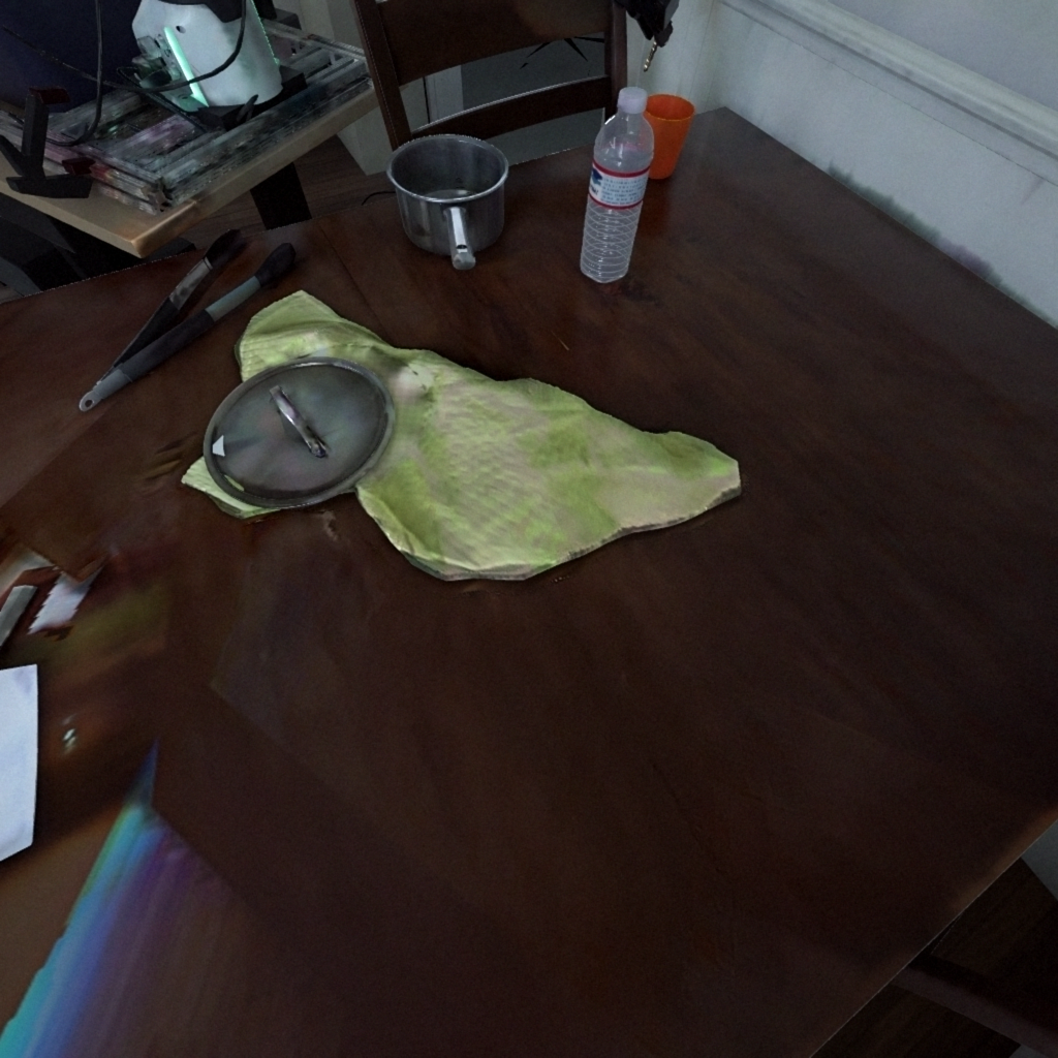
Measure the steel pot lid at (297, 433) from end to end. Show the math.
True size ≈ 19.5 cm
Edges: (210, 477), (388, 388)
Size in the image = sqrt((388 - 210)^2 + (477 - 388)^2) = 199 px
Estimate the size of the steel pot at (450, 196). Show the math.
True size ≈ 16.5 cm
Edges: (439, 254), (450, 134)
Size in the image = sqrt((450 - 439)^2 + (254 - 134)^2) = 121 px
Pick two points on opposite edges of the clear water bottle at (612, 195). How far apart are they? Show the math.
True size ≈ 6.2 cm
Edges: (589, 192), (642, 200)
Size in the image = sqrt((642 - 589)^2 + (200 - 192)^2) = 54 px
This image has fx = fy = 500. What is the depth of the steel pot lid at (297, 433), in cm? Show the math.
Distance = focal length * true size / size in the image = 500 * 19.5 / 199 = 49.0 cm
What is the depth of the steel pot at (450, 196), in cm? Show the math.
Distance = focal length * true size / size in the image = 500 * 16.5 / 121 = 68.2 cm
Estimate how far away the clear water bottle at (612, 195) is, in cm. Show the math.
Distance = focal length * true size / size in the image = 500 * 6.2 / 54 = 57.4 cm
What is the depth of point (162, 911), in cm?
33.7
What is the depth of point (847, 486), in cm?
51.7
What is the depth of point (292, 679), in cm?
41.1
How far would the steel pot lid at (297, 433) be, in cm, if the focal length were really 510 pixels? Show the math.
Distance = focal length * true size / size in the image = 510 * 19.5 / 199 = 50.0 cm
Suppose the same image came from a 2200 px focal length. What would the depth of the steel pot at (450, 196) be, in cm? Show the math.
Distance = focal length * true size / size in the image = 2200 * 16.5 / 121 = 300.0 cm
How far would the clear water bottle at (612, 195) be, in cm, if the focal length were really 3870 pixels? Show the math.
Distance = focal length * true size / size in the image = 3870 * 6.2 / 54 = 444.3 cm
